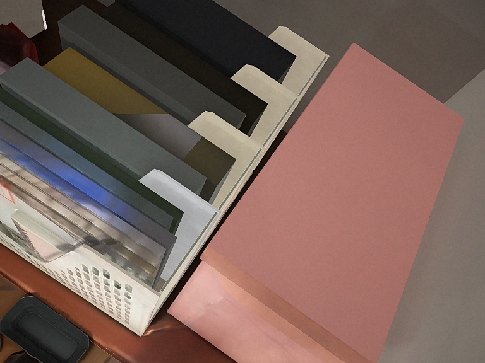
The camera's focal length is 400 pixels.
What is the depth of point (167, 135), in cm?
38.8
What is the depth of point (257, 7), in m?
0.697
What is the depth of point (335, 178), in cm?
35.8
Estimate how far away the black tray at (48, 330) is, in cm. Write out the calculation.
True size ≈ 10.9 cm
Edge pixels: (11, 308), (78, 360)
Apparent size = √((78 − 11)² + (360 − 308)²) = 85 px
Depth = focal length × true size / apparent size = 400 × 10.9 / 85 = 51.3 cm
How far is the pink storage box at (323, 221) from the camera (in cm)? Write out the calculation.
True size ≈ 15.3 cm
Edge pixels: (257, 175), (407, 279)
Apparent size = √((407 − 257)² + (279 − 175)²) = 183 px
Depth = focal length × true size / apparent size = 400 × 15.3 / 183 = 33.4 cm
